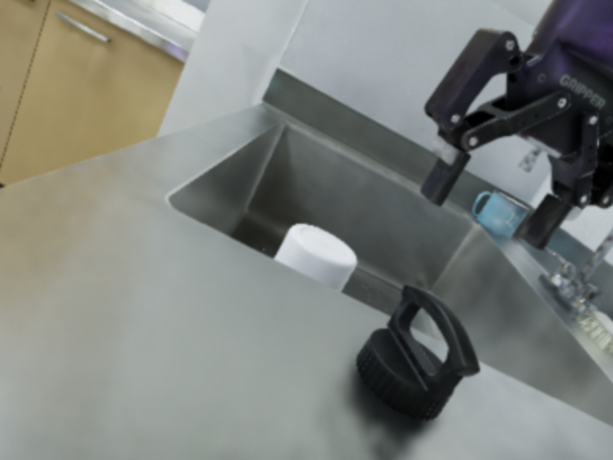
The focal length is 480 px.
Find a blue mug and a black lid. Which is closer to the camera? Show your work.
Blue mug: pixel (499, 212), depth ≈ 118.2 cm
Black lid: pixel (404, 379), depth ≈ 30.7 cm
Comparison: 30.7 < 118.2
Closer: black lid
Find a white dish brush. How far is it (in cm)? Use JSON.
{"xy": [596, 327], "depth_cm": 75.5}
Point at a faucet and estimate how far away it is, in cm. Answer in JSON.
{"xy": [571, 305], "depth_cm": 79.4}
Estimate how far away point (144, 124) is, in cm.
154.9
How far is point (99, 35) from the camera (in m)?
1.453
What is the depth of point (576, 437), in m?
0.406
